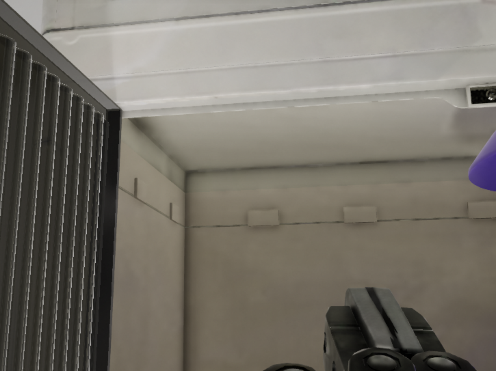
What is the depth gap between the gripper fingertips and the point at (58, 38), along the approach direction only, in centimetres? Answer in a sentence.
Answer:
In the pointing direction, the distance still to close between the jaws and the point at (58, 38) is 19.0 centimeters.
What move in the plane normal to the approach direction makes the tool tip face the point at (58, 38) head-on, in centimetres? Answer in a sentence.
Answer:
Pointing the fingers straight at the point at (58, 38) calls for a shift of 12.8 centimeters to the left and 7.7 centimeters up.
How far should you strafe to line up with the point at (190, 225), in centimetres? Answer in a sentence.
Answer:
Measured sideways from the fingers, the position of the point at (190, 225) is 7.4 centimeters to the left.
Tell me how far into the scene the point at (190, 225) sits, measured from the camera. Use centimetres. Answer in a sentence.
Answer:
In camera coordinates, the point at (190, 225) has a depth of 59.3 centimeters.
